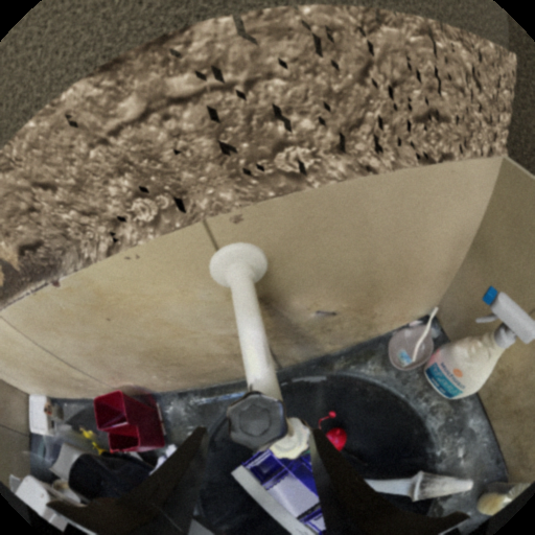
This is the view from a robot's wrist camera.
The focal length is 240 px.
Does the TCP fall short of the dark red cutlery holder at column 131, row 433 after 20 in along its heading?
no
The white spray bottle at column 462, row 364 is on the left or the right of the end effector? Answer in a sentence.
Relative to my fingers, the white spray bottle at column 462, row 364 is on my right.
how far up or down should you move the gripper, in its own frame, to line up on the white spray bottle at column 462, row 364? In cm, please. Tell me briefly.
It's 9.9 cm down in the gripper's frame.
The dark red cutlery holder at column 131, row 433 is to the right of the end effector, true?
no
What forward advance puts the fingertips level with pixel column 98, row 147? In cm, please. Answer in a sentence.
Along where the gripper points, the separation between its tips and pixel column 98, row 147 is 6.0 cm.
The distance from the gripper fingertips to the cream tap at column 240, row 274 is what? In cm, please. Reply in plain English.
Straight-line range from the fingertips to the cream tap at column 240, row 274: 12.5 cm.
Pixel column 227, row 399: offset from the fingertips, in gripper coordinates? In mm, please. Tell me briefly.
It's 75 mm left, 248 mm down and 279 mm forward.
